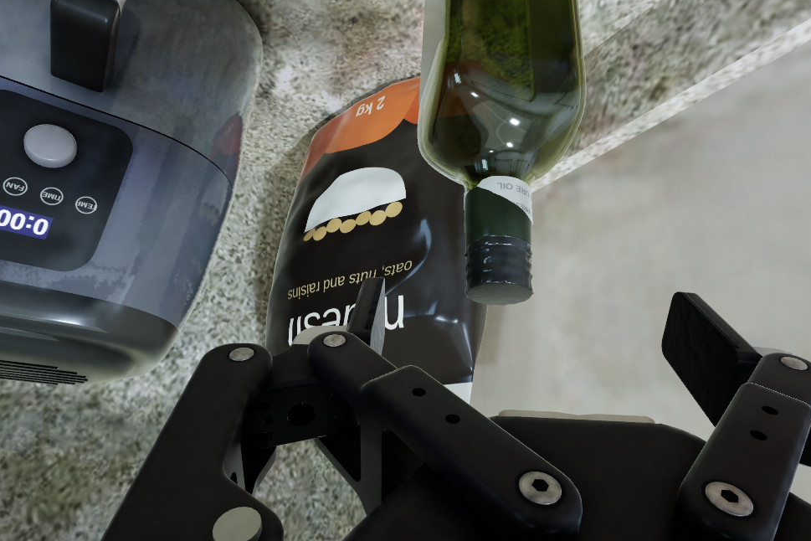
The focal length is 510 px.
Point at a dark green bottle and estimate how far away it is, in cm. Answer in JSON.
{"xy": [510, 100], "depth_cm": 22.7}
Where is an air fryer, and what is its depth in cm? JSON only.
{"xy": [45, 255], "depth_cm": 30.1}
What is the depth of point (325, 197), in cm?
50.7
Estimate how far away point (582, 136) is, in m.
0.463
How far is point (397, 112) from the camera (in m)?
0.500
